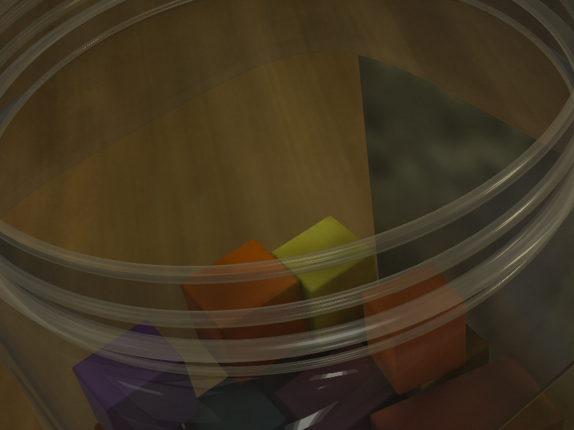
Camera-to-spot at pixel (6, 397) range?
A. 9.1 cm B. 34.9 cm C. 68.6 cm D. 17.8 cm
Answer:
B
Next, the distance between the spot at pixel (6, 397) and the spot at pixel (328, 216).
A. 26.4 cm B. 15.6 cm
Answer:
B
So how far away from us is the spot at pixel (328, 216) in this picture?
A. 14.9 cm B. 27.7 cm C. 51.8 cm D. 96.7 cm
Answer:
B
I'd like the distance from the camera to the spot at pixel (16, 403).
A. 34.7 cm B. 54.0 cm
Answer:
A
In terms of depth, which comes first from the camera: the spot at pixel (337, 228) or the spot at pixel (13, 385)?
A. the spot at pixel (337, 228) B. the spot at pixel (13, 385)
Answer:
A
